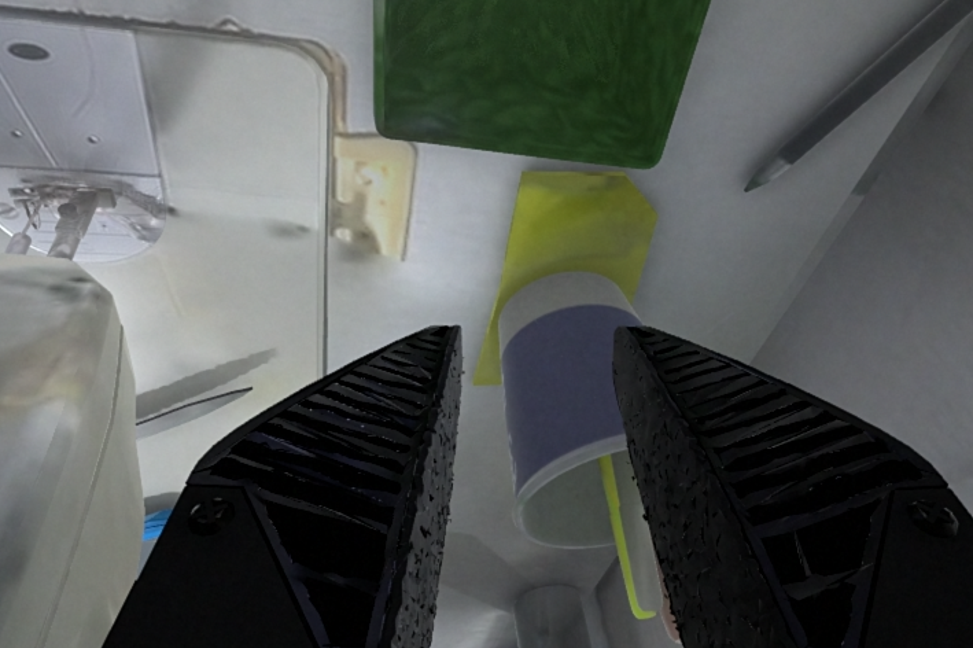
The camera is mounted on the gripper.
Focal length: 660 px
* **Cam view up-or-down from the tool axis for the thin grey pen at (916, 37):** Up
* **Wrist image vertical direction from the gripper's centerline for the point at (604, 367):** Down
* **gripper line to the point at (206, 74), vertical (wrist cam):** 2.5 centimetres up
* **the thin grey pen at (916, 37) left/right from fingers:** 14.4 centimetres right
* **the point at (206, 74) sideways distance from gripper:** 10.2 centimetres left
